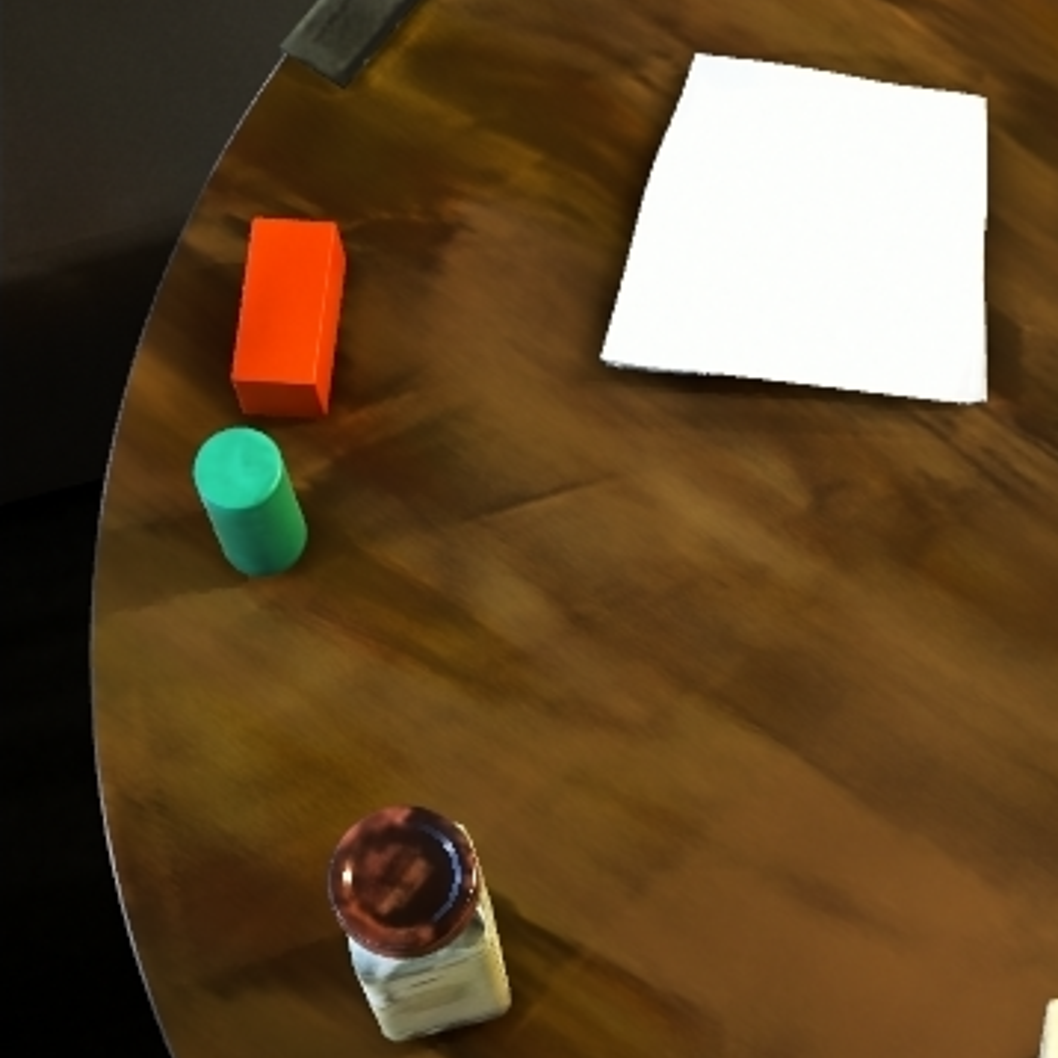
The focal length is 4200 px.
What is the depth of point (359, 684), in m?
1.386
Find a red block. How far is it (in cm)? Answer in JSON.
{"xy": [282, 379], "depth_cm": 139.3}
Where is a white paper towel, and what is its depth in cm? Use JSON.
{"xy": [858, 294], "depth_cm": 143.3}
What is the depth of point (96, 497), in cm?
249.5
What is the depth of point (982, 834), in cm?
136.8
